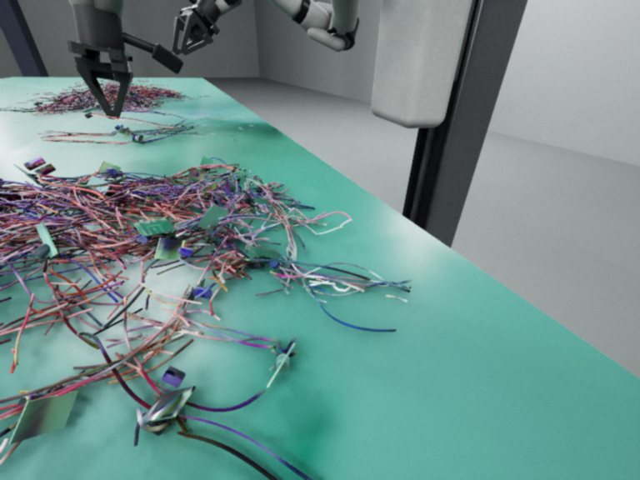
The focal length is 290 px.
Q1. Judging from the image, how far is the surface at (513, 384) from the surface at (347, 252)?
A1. It's about 147 mm.

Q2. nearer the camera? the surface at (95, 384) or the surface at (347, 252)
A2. The surface at (95, 384), it seems.

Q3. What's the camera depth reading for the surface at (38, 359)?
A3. Close to 163 mm.

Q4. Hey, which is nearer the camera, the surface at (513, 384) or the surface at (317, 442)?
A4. Looks like the surface at (317, 442).

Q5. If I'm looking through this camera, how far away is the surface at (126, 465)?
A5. 122 mm, roughly.

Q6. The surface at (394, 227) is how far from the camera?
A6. Estimated at 300 mm.

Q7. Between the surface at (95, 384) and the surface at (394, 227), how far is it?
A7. 260 mm

